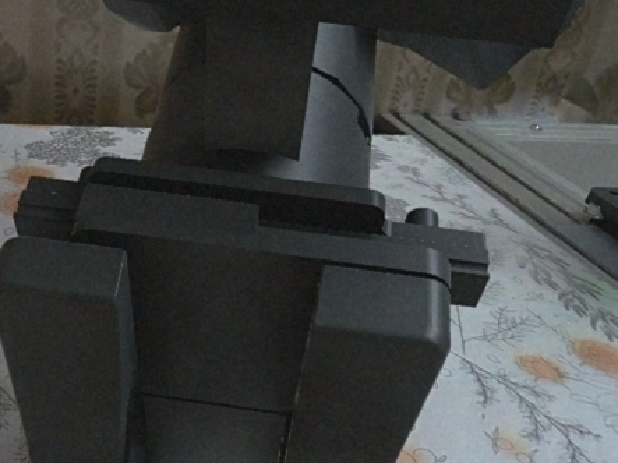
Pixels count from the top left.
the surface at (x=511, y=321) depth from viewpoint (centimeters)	41.5
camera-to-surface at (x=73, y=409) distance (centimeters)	13.2
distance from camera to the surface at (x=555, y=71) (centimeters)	76.8
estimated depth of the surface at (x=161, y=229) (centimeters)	12.7
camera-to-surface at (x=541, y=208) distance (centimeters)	57.4
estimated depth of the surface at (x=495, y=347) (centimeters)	38.9
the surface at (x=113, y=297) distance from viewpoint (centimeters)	11.9
